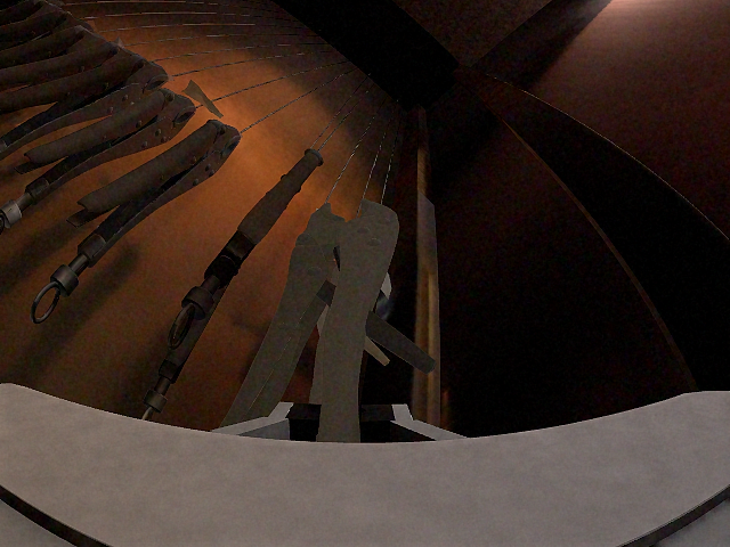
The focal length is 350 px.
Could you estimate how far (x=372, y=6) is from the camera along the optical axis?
3.398 feet

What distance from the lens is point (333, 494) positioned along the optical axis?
0.04 metres

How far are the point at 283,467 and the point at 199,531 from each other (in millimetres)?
19

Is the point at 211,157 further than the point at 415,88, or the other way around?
the point at 415,88

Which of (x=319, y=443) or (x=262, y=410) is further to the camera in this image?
(x=262, y=410)

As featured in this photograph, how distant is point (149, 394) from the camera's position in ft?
0.60

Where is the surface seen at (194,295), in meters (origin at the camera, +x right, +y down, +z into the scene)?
(-0.083, 0.011, 0.154)

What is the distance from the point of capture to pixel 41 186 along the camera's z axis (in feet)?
0.47

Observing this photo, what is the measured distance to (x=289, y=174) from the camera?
228 millimetres

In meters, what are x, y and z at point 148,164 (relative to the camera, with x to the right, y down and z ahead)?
(-0.129, -0.065, 0.172)

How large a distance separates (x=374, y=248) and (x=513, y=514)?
0.493 ft

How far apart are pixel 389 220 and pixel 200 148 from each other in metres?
0.15

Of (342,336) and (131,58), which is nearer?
(342,336)

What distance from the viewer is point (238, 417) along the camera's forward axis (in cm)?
8.9

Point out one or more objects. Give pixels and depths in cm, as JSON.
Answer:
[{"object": "locking pliers", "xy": [324, 230], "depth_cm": 20.5}, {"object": "hanging pliers", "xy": [245, 229], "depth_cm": 15.4}]

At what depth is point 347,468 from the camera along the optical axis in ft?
0.15

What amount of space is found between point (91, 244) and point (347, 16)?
4.403 ft

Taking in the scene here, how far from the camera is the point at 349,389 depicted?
3.97 inches
